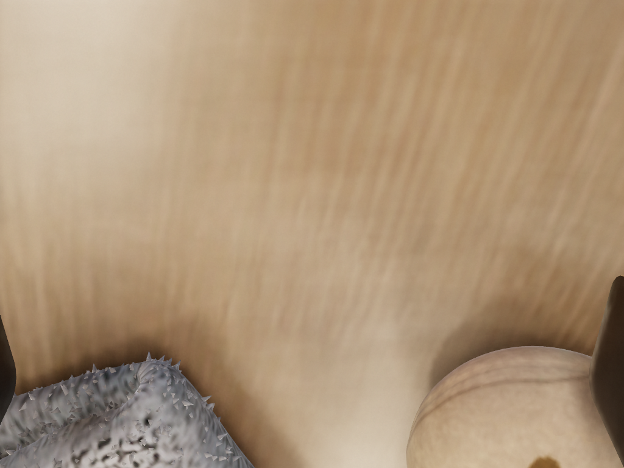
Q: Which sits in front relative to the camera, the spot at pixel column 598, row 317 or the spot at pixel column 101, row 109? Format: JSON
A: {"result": "spot at pixel column 101, row 109"}
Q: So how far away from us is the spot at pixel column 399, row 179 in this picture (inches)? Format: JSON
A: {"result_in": 4.8}
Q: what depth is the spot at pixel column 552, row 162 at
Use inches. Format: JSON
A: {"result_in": 4.7}
